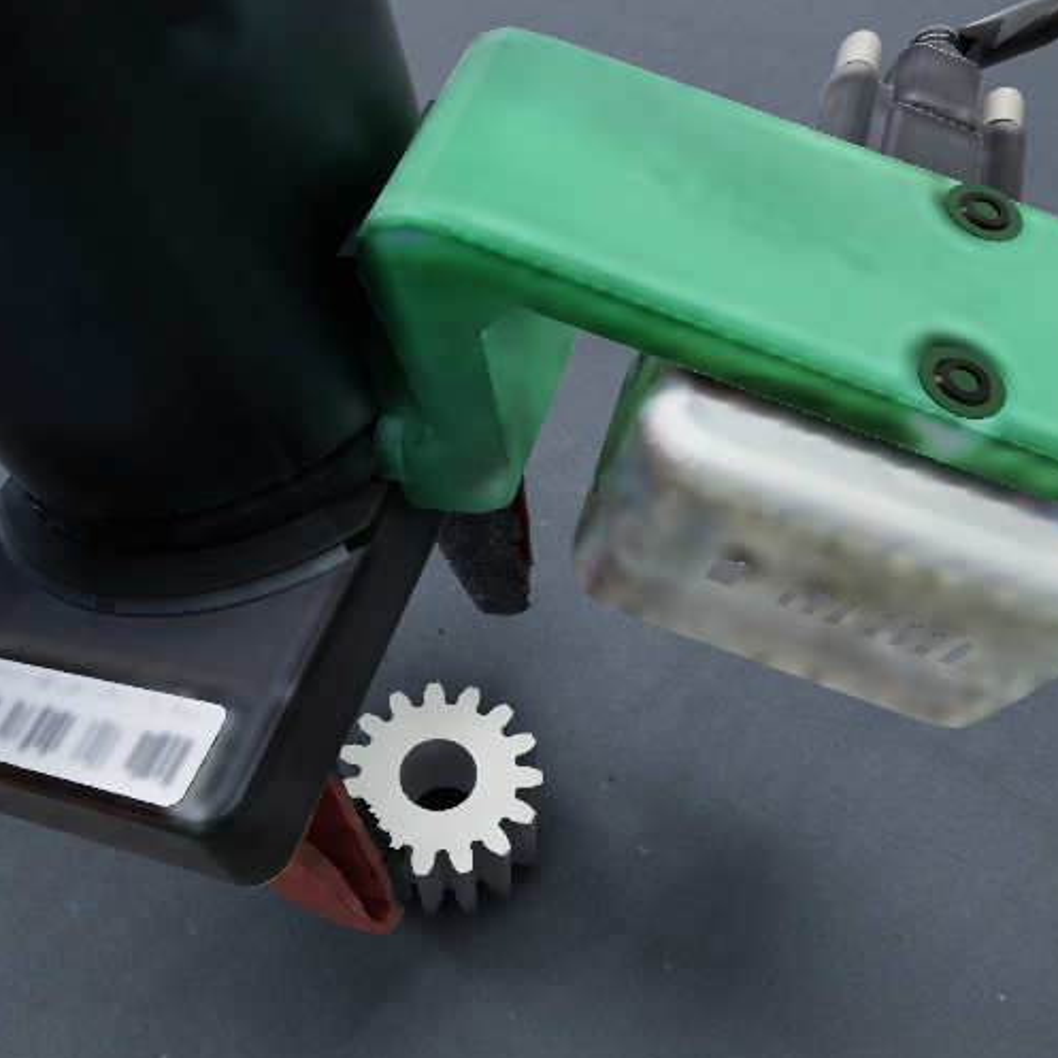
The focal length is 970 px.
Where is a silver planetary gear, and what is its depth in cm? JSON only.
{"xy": [463, 852], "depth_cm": 18.5}
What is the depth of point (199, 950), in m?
0.205
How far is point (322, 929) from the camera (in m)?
0.205
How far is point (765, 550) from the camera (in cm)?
7.7
